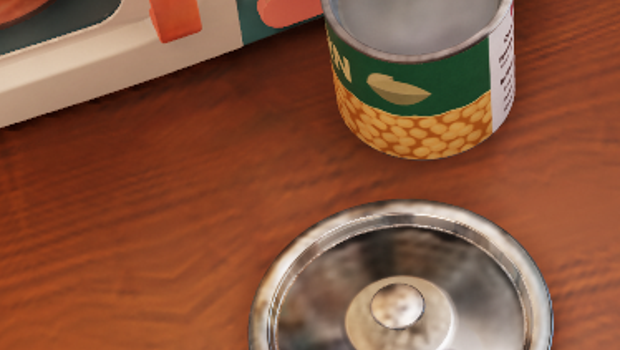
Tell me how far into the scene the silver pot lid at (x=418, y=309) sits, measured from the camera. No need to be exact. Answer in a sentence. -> The estimated depth of the silver pot lid at (x=418, y=309) from the camera is 59 cm.
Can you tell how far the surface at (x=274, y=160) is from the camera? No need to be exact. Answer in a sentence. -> The camera depth at the surface at (x=274, y=160) is 66 cm.
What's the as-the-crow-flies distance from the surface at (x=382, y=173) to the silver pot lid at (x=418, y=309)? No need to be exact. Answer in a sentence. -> A straight line from the surface at (x=382, y=173) to the silver pot lid at (x=418, y=309) would be 7 cm long.
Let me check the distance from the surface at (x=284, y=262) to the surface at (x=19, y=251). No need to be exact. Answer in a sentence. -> As the crow flies, the surface at (x=284, y=262) to the surface at (x=19, y=251) is 10 cm.
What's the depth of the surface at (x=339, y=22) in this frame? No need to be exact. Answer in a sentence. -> The range from the camera to the surface at (x=339, y=22) is 62 cm.
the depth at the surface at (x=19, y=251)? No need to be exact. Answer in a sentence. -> The distance from the camera to the surface at (x=19, y=251) is 64 cm.
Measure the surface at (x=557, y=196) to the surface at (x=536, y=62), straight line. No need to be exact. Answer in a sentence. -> The Euclidean distance from the surface at (x=557, y=196) to the surface at (x=536, y=62) measures 6 cm.
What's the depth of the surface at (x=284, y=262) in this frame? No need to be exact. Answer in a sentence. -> Judging by eye, the surface at (x=284, y=262) is 62 cm from the camera.
